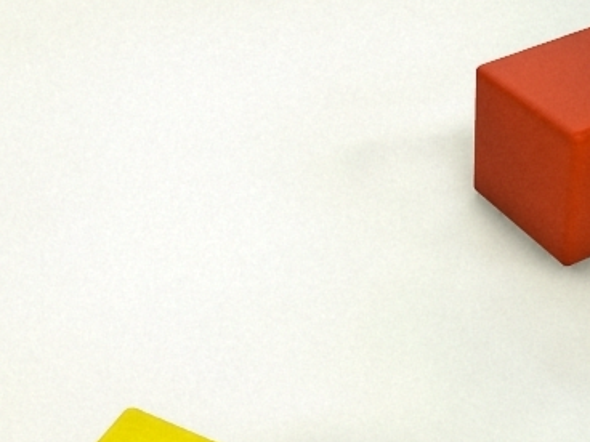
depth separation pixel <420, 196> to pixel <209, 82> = 6.9 centimeters
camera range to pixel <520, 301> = 34.5 centimeters
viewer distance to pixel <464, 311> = 34.3 centimeters
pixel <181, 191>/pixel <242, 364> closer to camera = pixel <242, 364>
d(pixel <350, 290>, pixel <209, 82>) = 14.1 centimeters
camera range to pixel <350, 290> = 35.3 centimeters
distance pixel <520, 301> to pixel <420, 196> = 6.0 centimeters
